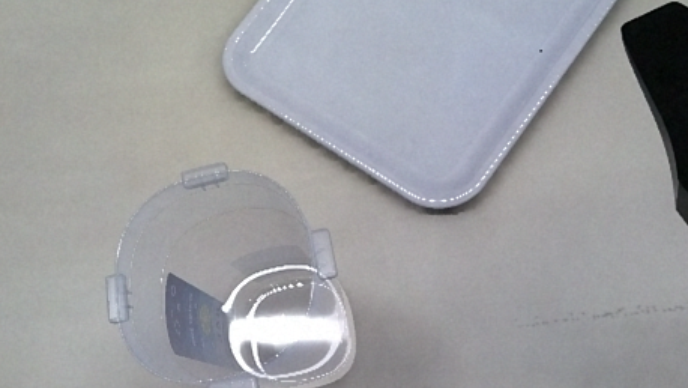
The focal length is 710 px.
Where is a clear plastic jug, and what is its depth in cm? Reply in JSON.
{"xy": [227, 236], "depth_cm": 34.2}
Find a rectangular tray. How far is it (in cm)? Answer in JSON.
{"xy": [404, 12], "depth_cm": 46.9}
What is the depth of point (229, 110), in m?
0.476
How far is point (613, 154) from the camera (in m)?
0.411
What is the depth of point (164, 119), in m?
0.485
